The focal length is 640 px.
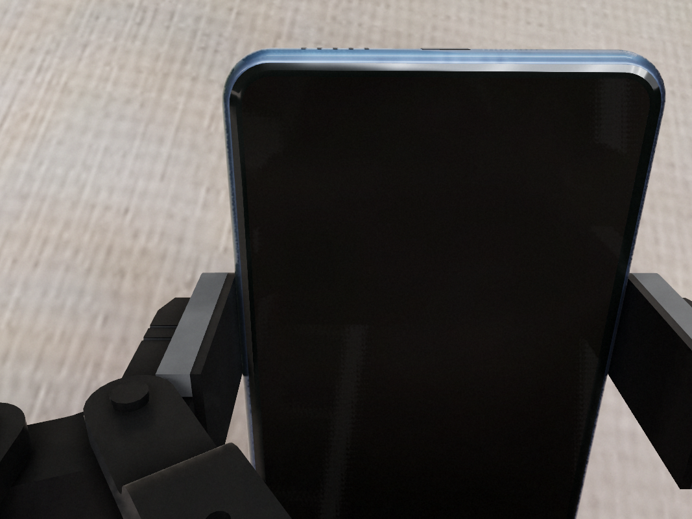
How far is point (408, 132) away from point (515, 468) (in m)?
0.078

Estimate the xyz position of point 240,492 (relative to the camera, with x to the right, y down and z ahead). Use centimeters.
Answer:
(-1.1, 2.3, 6.4)

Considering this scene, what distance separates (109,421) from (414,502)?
8.2cm

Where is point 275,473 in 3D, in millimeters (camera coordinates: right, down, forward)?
(-15, 46, 139)

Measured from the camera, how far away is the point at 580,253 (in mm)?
116

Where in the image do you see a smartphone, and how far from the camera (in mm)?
(395, 375), 128 mm

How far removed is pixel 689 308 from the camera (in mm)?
111

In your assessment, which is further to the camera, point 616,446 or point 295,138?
point 616,446

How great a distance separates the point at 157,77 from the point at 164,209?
85 millimetres

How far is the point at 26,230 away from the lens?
0.308 meters

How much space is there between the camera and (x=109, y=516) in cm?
8.5

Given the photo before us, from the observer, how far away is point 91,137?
1.099 ft

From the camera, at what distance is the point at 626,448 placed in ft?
1.010

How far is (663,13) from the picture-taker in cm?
44.7

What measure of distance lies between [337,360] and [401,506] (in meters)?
0.041

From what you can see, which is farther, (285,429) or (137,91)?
(137,91)

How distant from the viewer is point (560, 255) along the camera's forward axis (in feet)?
0.382

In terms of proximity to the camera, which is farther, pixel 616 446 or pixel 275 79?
pixel 616 446
